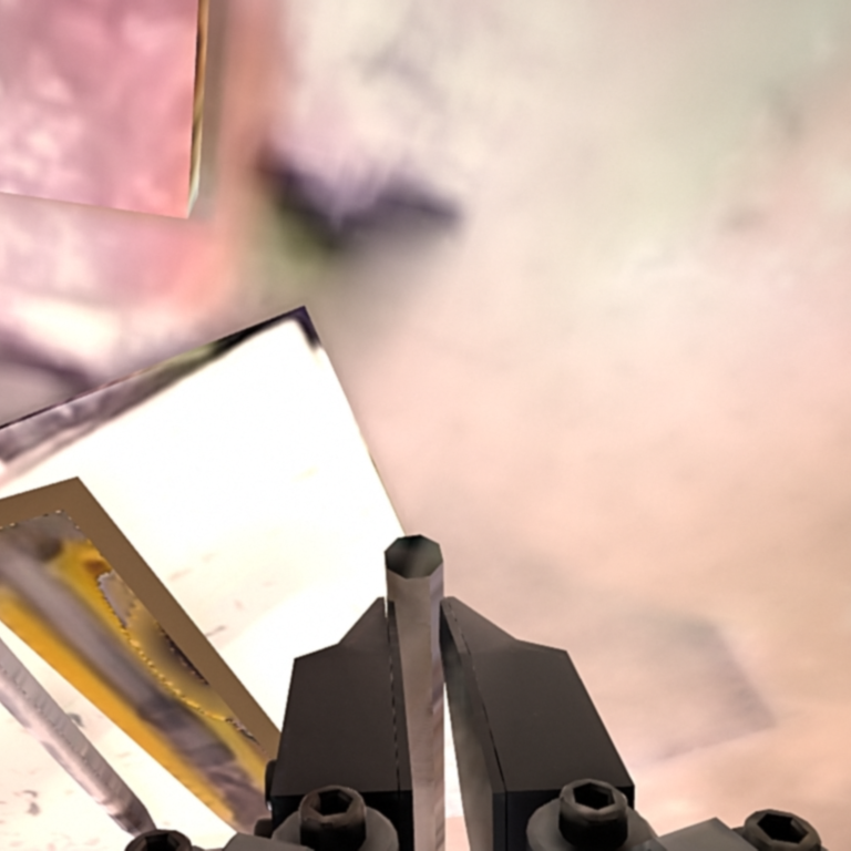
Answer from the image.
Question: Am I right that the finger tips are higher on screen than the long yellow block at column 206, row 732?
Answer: yes

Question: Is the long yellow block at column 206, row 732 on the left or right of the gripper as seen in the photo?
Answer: left

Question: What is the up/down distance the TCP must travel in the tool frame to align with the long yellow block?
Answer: 8 cm down

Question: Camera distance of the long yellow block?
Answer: 24 cm

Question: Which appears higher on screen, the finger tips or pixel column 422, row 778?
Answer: the finger tips

